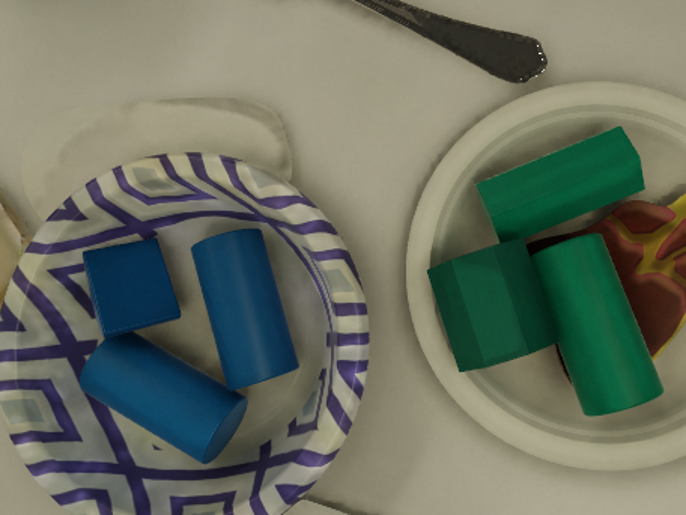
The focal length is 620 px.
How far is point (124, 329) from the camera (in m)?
0.24
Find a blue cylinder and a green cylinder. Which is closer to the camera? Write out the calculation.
Blue cylinder: at (146, 368), depth ≈ 24.4 cm
Green cylinder: at (611, 354), depth ≈ 21.0 cm
Compare the depths: 21.0 < 24.4
Closer: green cylinder
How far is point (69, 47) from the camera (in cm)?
30.1
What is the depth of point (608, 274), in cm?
21.9
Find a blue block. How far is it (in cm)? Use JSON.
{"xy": [128, 300], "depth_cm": 25.0}
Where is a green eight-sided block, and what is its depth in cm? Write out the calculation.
Position in the image: (486, 316)
Edge pixels: (474, 251), (510, 359)
Size in the image = √((510 − 474)² + (359 − 251)²) = 114 px
Real size ≈ 4.0 cm
Distance from the camera = focal length × real size / size in the image = 620 × 4.0 / 114 = 21.8 cm
